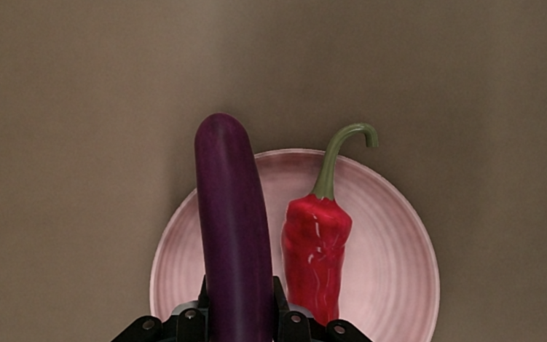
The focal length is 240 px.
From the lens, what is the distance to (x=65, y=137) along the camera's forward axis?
16.0cm

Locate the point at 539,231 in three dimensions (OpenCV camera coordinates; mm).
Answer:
(208, 47, 235)

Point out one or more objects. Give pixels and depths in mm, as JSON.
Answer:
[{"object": "purple eggplant", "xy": [234, 322], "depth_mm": 122}, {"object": "red chili pepper", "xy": [309, 215], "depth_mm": 148}]

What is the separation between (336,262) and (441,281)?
120 mm

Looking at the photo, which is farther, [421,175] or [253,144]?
[421,175]

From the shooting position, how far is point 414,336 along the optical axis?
0.644 feet

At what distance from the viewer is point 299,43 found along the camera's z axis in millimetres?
187

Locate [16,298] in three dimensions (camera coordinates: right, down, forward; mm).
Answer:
(-208, 102, 163)

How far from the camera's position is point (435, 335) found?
8.94 inches

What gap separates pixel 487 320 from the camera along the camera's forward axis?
0.234m

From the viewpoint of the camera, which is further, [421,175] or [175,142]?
[421,175]

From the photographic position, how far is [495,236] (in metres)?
0.229

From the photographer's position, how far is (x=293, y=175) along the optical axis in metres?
0.184

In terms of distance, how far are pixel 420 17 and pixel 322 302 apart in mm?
225

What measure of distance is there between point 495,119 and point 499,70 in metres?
0.039

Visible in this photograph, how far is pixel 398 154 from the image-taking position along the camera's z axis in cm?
20.8

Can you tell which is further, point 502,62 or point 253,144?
point 502,62

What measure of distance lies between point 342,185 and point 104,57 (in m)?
0.209
